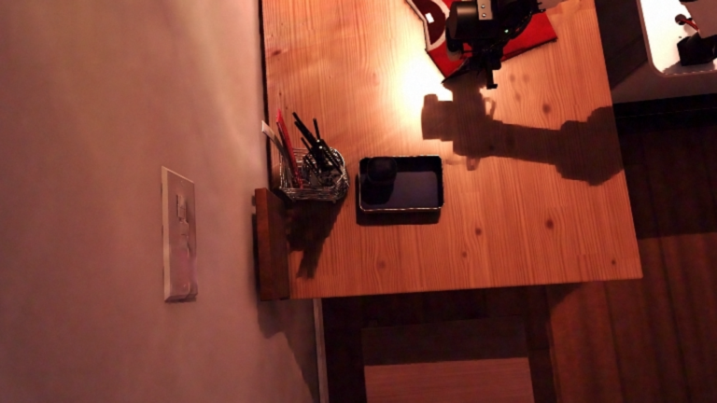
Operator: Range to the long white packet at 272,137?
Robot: 82 cm
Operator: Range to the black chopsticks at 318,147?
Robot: 79 cm
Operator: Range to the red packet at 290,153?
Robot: 88 cm
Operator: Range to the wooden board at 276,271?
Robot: 87 cm
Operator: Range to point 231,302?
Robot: 74 cm
